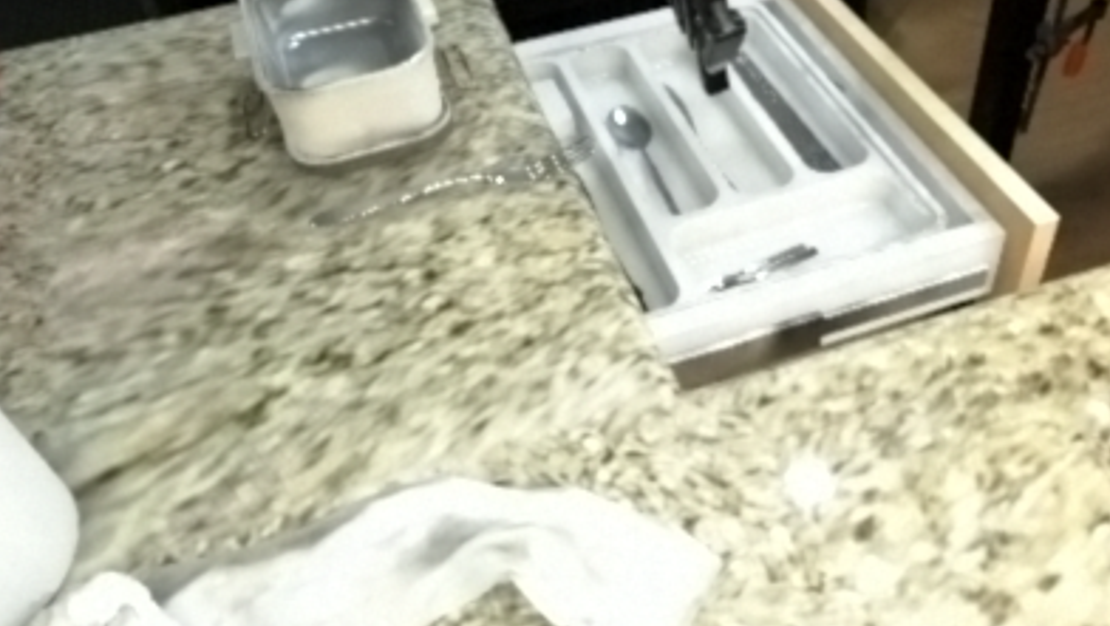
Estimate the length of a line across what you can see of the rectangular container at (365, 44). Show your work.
Actual span ≈ 12.0 cm
Opposite edges: (255, 72), (430, 28)
Span in the image = √((430 - 255)² + (72 - 28)²) = 180 px
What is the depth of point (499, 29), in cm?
83.2
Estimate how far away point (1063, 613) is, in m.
0.452
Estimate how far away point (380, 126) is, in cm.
68.6
